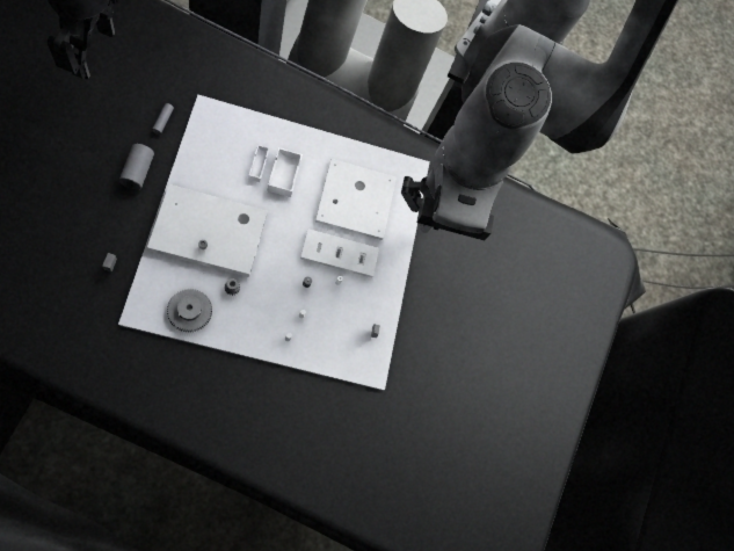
* **the white task board located at (338, 190) camera range:** 107.9cm
* **the thick grey cylinder located at (135, 169) z distance from camera:** 100.6cm
* **the thick grey cylinder located at (135, 169)–the large grey gear located at (194, 298) distance:** 21.1cm
* **the point at (503, 505) distance from lens:** 99.4cm
* **which farther the point at (415, 139) or the large grey gear located at (194, 298):** The point at (415, 139)
* **the point at (626, 180)/the point at (511, 222) closer to camera:** The point at (511, 222)
* **d(the white task board located at (338, 190), the point at (415, 139)):** 17.4cm
